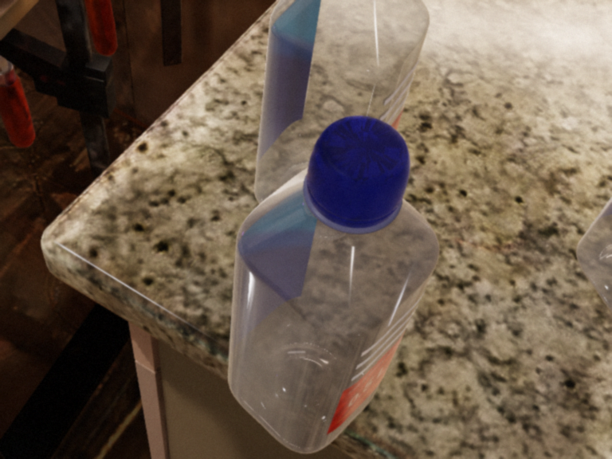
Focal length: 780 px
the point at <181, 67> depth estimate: 49 inches.
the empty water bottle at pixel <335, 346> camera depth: 10 inches.
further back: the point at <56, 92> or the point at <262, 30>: The point at <56, 92>.
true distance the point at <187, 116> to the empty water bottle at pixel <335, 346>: 10 inches.
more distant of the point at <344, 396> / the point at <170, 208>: The point at <170, 208>.
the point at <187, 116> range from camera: 18 inches.
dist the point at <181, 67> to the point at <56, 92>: 25 inches.
